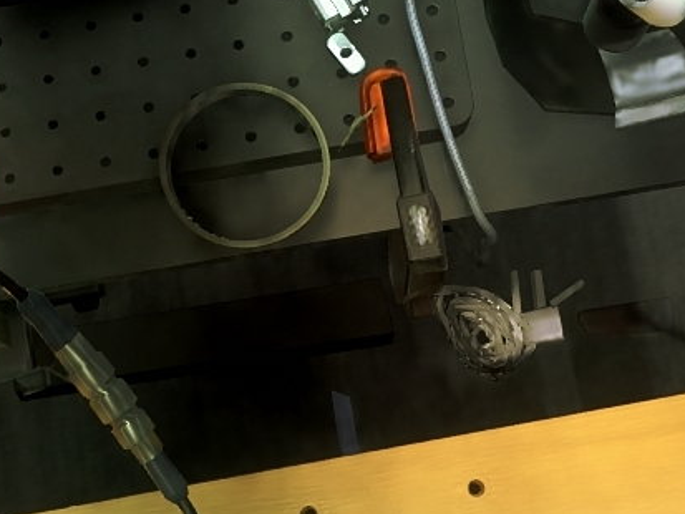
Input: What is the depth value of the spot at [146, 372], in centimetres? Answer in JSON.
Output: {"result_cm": 136.2}
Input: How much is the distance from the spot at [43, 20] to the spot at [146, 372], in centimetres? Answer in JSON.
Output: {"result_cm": 76.8}
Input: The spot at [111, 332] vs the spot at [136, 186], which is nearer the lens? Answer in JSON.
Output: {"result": "spot at [136, 186]"}
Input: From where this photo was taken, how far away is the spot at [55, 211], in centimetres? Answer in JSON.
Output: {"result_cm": 63.3}
